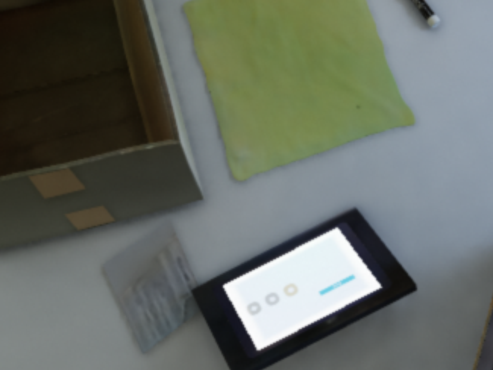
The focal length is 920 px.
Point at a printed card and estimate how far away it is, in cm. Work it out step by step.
Position in the image: (144, 281)
Endpoints: (136, 242), (175, 330)
Size in the image = sqrt((175 - 136)**2 + (330 - 242)**2) = 96 px
True size ~ 15.7 cm
Depth = focal length * true size / size in the image = 920 * 15.7 / 96 = 150.5 cm
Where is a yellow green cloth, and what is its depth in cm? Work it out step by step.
Position in the image: (258, 59)
Endpoints: (209, 93), (379, 37)
Size in the image = sqrt((379 - 209)**2 + (93 - 37)**2) = 179 px
True size ~ 31.4 cm
Depth = focal length * true size / size in the image = 920 * 31.4 / 179 = 161.4 cm
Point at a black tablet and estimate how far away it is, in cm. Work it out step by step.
Position in the image: (331, 253)
Endpoints: (213, 336), (386, 247)
Size in the image = sqrt((386 - 213)**2 + (336 - 247)**2) = 195 px
True size ~ 29.3 cm
Depth = focal length * true size / size in the image = 920 * 29.3 / 195 = 138.2 cm
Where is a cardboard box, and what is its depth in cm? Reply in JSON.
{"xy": [62, 90], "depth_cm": 159.7}
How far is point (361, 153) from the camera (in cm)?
153.6
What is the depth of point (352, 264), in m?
1.39
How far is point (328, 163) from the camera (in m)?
1.53
